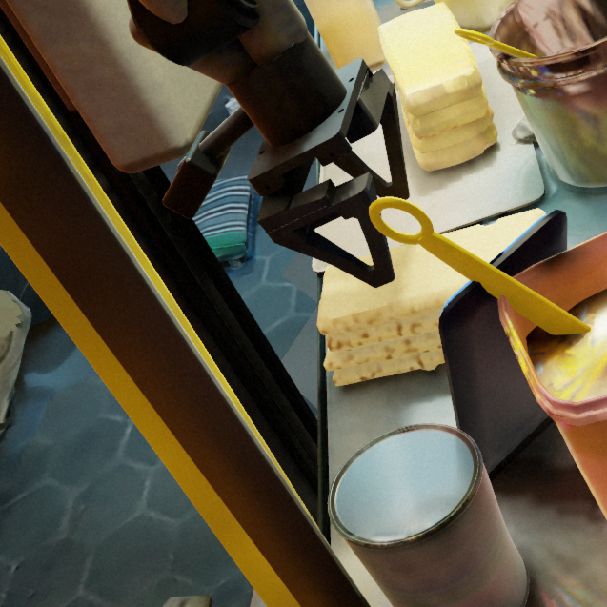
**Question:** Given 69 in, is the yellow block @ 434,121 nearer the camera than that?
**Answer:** yes

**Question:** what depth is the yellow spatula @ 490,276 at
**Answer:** ~15.6 in

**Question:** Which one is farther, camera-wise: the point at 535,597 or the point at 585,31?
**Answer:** the point at 585,31

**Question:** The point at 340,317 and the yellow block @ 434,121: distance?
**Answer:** ~9.1 in

